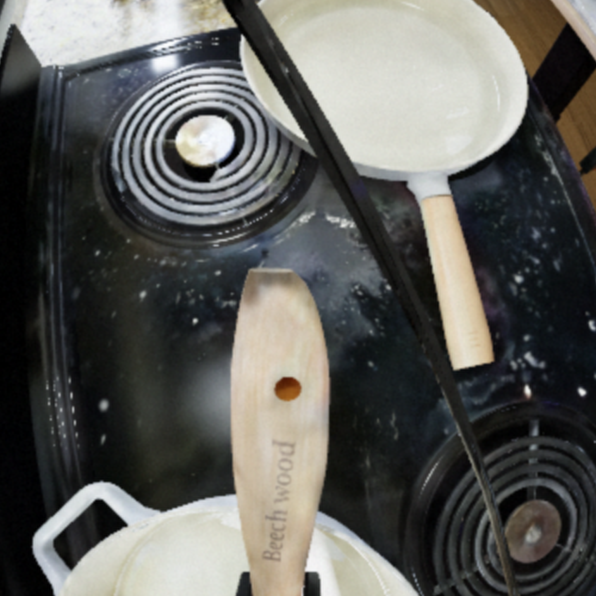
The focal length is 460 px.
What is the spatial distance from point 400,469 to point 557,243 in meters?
0.267

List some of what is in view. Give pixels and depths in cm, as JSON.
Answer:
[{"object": "wooden utensil", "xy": [290, 443], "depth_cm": 9.8}, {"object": "pan", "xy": [433, 111], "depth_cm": 41.6}]

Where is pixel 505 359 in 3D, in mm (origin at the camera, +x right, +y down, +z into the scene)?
(184, 56, 383)

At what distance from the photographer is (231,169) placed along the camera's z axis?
0.415m

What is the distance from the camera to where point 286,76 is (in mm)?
80

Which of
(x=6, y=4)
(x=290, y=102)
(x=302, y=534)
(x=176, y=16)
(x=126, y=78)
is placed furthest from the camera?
(x=176, y=16)

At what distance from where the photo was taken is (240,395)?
9.7 centimetres

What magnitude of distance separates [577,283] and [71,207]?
1.662 ft

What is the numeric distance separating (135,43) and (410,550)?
66.4 cm

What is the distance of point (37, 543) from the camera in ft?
0.756

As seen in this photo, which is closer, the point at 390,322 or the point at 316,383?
the point at 316,383

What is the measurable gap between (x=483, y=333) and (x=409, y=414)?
92 millimetres

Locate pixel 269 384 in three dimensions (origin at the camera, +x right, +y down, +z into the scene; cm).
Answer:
(-0.6, 1.8, 9.5)

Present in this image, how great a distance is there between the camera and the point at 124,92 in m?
0.450

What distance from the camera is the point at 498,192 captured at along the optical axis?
0.425m

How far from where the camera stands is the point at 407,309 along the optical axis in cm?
9.6

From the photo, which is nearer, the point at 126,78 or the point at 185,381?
the point at 185,381

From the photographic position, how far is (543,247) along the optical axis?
0.411 meters
